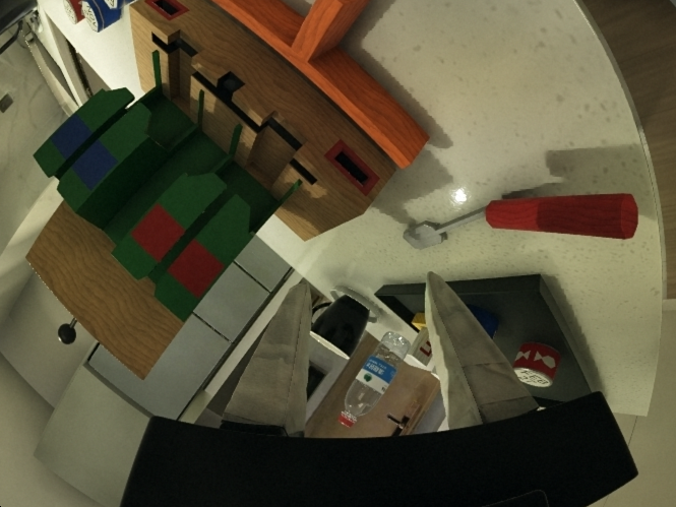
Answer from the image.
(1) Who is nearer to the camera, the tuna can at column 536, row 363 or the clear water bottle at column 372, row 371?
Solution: tuna can
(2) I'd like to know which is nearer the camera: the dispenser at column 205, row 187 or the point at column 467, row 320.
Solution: point at column 467, row 320
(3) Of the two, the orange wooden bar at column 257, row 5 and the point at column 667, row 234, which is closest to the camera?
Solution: orange wooden bar at column 257, row 5
